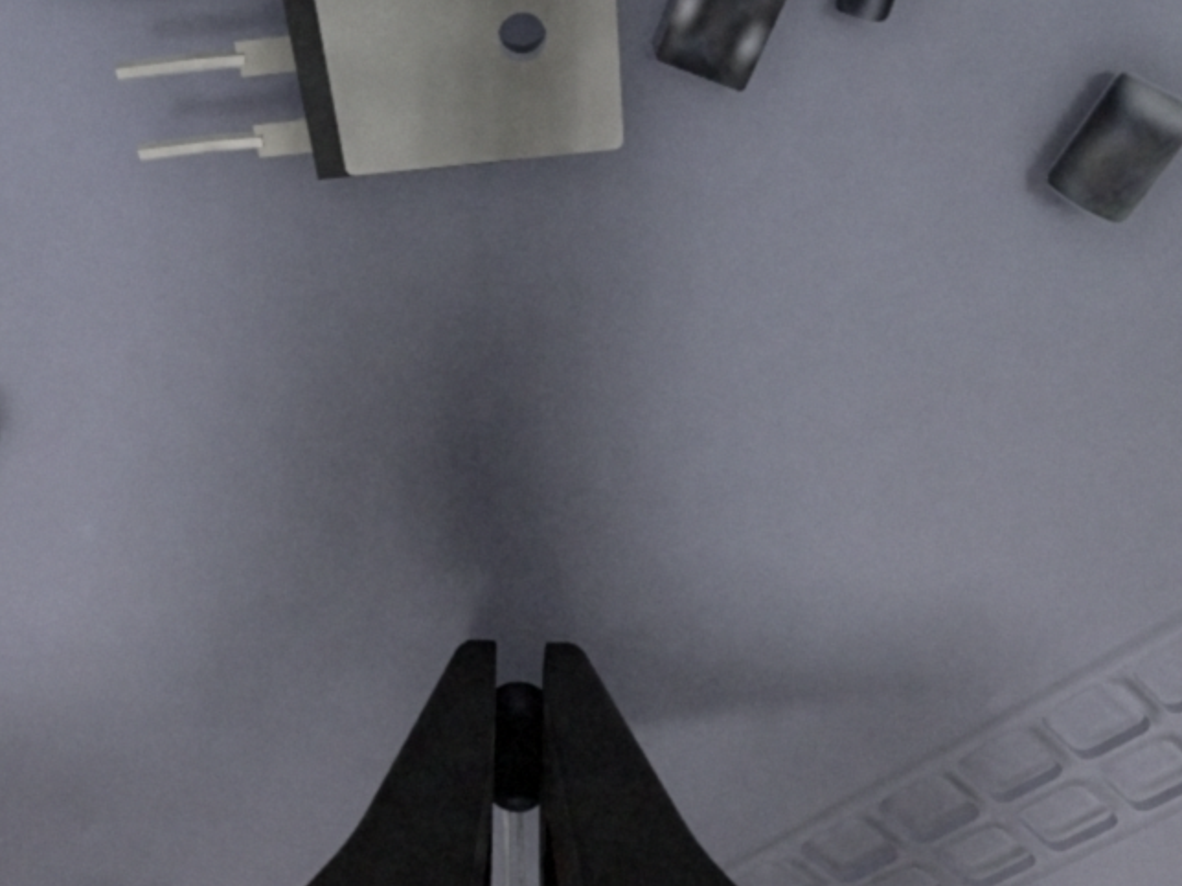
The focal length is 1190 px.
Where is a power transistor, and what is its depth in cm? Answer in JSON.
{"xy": [368, 43], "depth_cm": 7.3}
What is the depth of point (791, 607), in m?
0.10
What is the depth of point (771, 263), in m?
0.09
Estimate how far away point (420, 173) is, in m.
0.08
